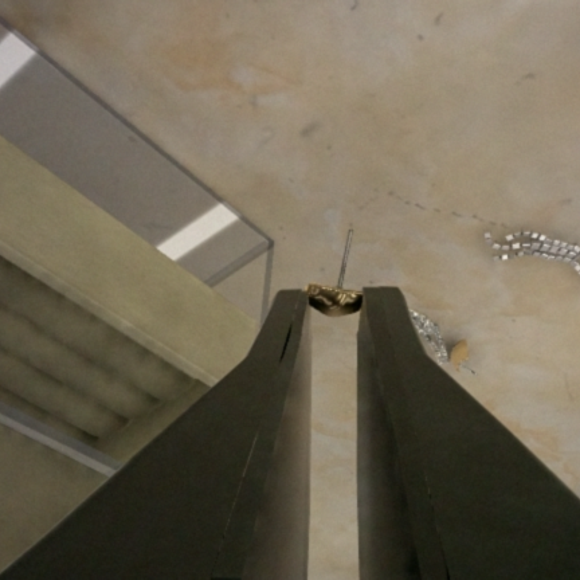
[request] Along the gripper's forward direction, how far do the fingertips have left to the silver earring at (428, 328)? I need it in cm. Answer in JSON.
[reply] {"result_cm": 12.7}
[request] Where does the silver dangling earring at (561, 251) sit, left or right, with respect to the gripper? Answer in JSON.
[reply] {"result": "right"}
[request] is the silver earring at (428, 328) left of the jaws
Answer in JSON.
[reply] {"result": false}
